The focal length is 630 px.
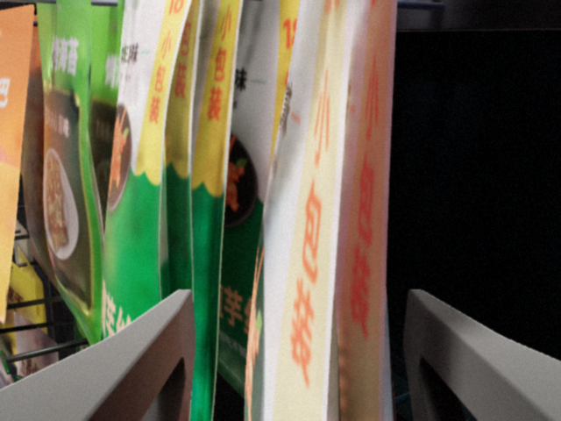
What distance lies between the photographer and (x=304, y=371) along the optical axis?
98mm

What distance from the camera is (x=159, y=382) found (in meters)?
0.098

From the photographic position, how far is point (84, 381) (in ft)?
0.254

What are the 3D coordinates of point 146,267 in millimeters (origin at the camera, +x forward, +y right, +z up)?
(273, -58, -24)

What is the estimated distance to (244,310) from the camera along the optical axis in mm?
389

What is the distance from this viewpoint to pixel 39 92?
1.878 feet

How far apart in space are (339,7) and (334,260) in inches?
1.29

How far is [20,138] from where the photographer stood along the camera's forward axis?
0.515 meters

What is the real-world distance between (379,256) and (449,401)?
3.7 cm

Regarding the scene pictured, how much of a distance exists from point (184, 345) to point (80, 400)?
4.7 centimetres

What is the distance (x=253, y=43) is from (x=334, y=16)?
28.6 cm

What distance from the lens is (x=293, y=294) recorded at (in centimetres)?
10.8

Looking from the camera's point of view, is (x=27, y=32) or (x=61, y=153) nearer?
(x=61, y=153)

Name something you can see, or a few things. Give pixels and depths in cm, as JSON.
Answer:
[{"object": "green seaweed bag", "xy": [59, 42], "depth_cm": 42.7}]

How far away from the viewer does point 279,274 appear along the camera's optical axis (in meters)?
0.123

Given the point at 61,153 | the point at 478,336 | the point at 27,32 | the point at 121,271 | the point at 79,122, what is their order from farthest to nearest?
the point at 27,32
the point at 61,153
the point at 79,122
the point at 121,271
the point at 478,336

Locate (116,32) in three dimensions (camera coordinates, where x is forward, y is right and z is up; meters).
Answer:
(0.459, -0.119, 0.128)

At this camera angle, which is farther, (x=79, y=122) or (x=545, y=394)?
(x=79, y=122)
